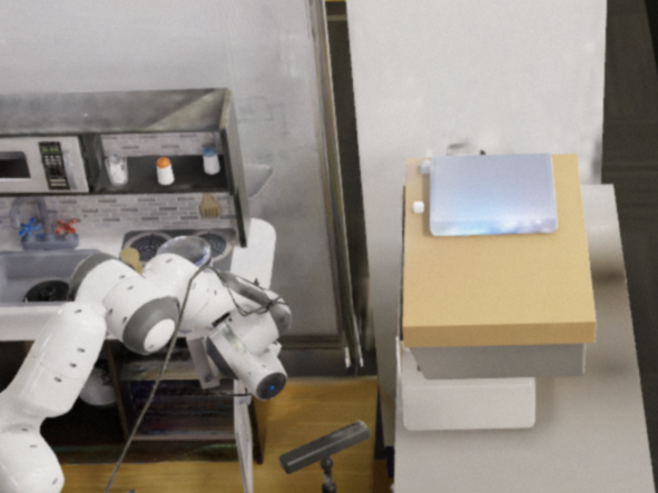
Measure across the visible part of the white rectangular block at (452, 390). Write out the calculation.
Physical size ≈ 23.7 cm
Endpoints: (401, 390), (535, 390)
Size in the image = 535 − 401 = 134 px
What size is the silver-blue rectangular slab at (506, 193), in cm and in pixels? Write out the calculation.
Physical size ≈ 23.0 cm
Endpoints: (430, 196), (555, 192)
Size in the image = √((555 − 430)² + (196 − 192)²) = 125 px
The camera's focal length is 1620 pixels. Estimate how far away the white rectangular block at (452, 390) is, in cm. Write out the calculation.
Distance from the camera = focal length × physical size / size in the image = 1620 × 23.7 / 134 = 286.5 cm
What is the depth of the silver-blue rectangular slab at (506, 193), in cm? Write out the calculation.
Distance from the camera = focal length × physical size / size in the image = 1620 × 23.0 / 125 = 298.1 cm
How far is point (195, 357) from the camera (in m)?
3.316
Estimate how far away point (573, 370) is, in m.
2.871
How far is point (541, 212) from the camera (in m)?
2.930
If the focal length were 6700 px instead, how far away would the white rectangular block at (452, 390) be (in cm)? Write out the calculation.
Distance from the camera = focal length × physical size / size in the image = 6700 × 23.7 / 134 = 1185.0 cm
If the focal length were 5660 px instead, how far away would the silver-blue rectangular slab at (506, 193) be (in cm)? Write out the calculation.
Distance from the camera = focal length × physical size / size in the image = 5660 × 23.0 / 125 = 1041.4 cm
